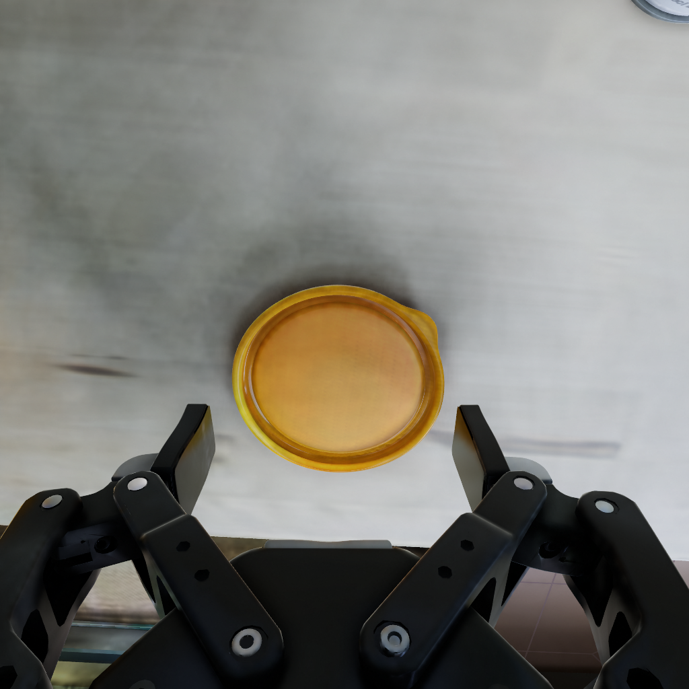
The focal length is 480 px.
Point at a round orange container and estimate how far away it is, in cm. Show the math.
Position in the image: (322, 371)
Edges: (232, 378), (443, 378)
Size in the image = 443 - 232 = 211 px
Physical size ≈ 7.9 cm
Distance = focal length × physical size / size in the image = 480 × 7.9 / 211 = 18.0 cm
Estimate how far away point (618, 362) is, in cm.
18.2
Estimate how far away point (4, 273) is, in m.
0.17
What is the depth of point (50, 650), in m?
0.11
